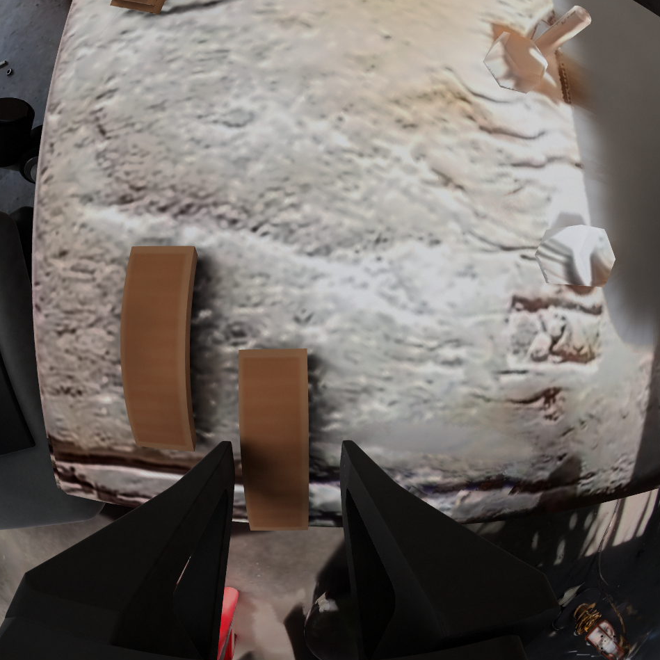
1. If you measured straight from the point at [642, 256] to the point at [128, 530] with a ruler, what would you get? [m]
0.205 m
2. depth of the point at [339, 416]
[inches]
5.0 in
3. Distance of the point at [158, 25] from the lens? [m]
0.103 m
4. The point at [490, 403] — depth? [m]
0.134 m
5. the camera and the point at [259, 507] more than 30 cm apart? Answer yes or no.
No
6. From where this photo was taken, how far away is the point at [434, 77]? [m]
0.116 m
